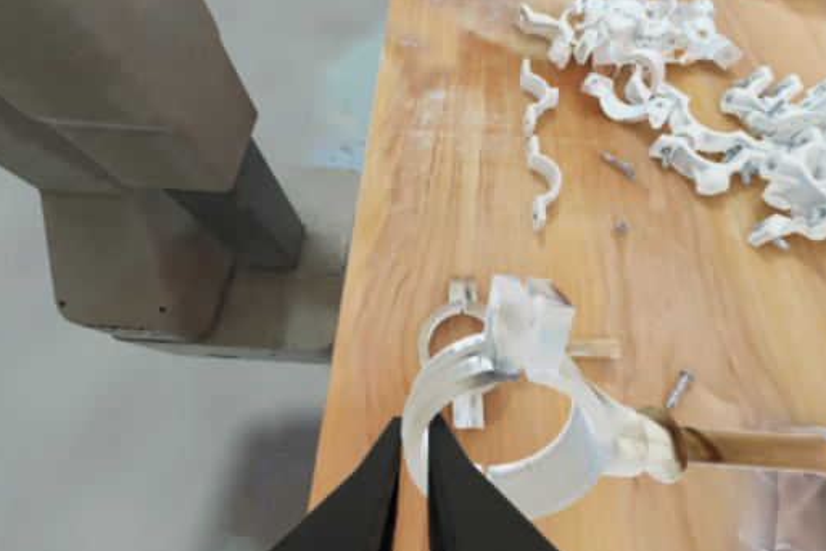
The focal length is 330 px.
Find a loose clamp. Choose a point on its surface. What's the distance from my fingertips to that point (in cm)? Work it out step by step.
Where the fingertips would meet: pixel (415, 431), depth ≈ 10.7 cm
Loose clamp: pixel (706, 49), depth ≈ 34.8 cm
Ahead = object depth - fingertip depth = 34.8 - 10.7 = 24.1 cm
Right of the fingertips ≈ 29.8 cm
Down from the fingertips ≈ -29.3 cm
Distance = √(ahead² + right² + down²) = √(24.1² + 29.8² + (-29.3)²) = 48.2 cm
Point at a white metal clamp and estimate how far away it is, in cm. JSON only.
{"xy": [541, 316], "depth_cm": 7.9}
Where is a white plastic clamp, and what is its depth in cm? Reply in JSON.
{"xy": [546, 163], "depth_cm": 27.2}
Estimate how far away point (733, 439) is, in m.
0.101
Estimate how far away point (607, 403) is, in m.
0.096
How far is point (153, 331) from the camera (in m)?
0.618
